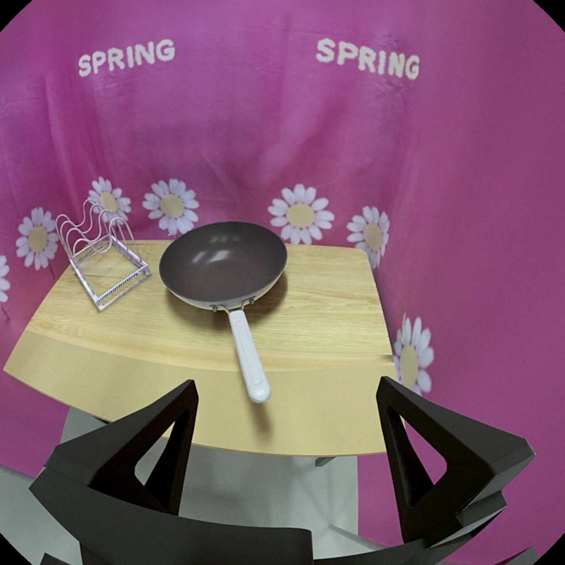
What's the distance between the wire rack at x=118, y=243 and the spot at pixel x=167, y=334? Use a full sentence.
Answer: The Euclidean distance from the wire rack at x=118, y=243 to the spot at pixel x=167, y=334 measures 43.3 centimetres.
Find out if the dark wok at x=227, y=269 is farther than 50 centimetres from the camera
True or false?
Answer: True.
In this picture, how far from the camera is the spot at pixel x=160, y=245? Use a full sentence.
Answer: Looking through the camera, the spot at pixel x=160, y=245 is about 80.1 centimetres away.
